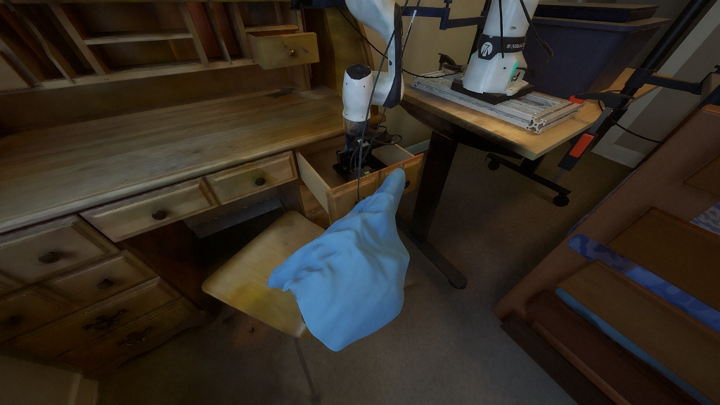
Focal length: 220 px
Judging by depth only, is the wooden furniture located at (53, 292) nearer to the viewer than the light blue cloth located at (341, 295)? Answer yes or no.
=> no
how far away is the point at (494, 105) from the camera in this shot
In centimeters, please. Leave out the unit.
=> 68.3
How far from the camera would you say the point at (460, 205) is in centimeters? Leave out the unit.
=> 159.1
How far would I have to move to get from the light blue cloth located at (341, 295) to the wooden furniture located at (53, 292) in a straight line in centimeters? Leave out the unit.
=> 86.5
depth of the point at (174, 247)
In centimeters, please. Leave out the unit.
=> 95.2
Which sits in front relative to the camera, the point at (619, 384) or the point at (460, 389)?
=> point at (619, 384)
How far is the point at (244, 353) from me, looking through this camera in centimeters? Leave out the unit.
=> 93.7
please estimate depth for the point at (540, 72)
In centimeters, please. Leave out the unit.
=> 84.0
